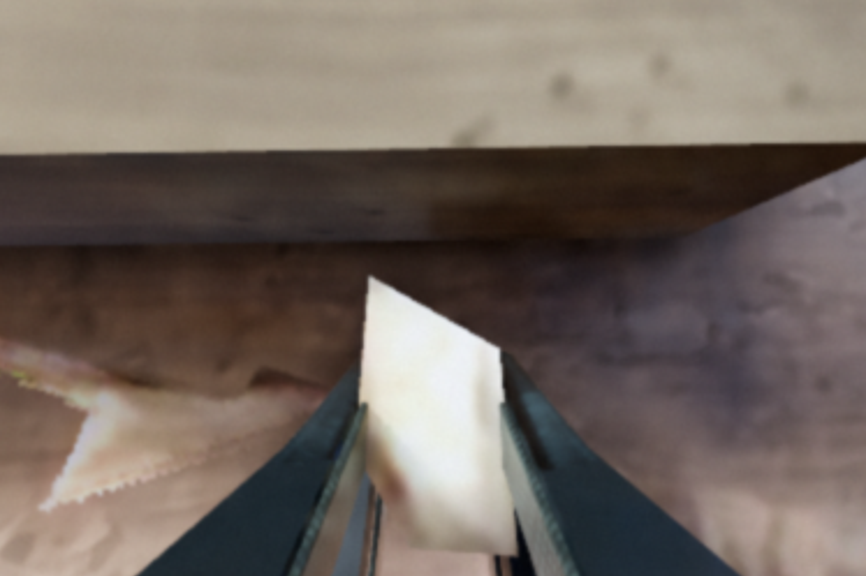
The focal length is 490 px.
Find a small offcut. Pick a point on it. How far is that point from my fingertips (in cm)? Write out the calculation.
Where the fingertips would meet: pixel (431, 381), depth ≈ 9.8 cm
Small offcut: pixel (450, 445), depth ≈ 7.3 cm
Ahead = object depth − fingertip depth = 7.3 − 9.8 = -2.5 cm
Right of the fingertips ≈ 0.3 cm
Down from the fingertips ≈ 0.4 cm
Distance = √(ahead² + right² + down²) = √((-2.5)² + 0.3² + 0.4²) = 2.5 cm
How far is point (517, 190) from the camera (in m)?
0.08
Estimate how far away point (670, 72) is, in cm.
6.7
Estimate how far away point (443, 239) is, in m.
0.12
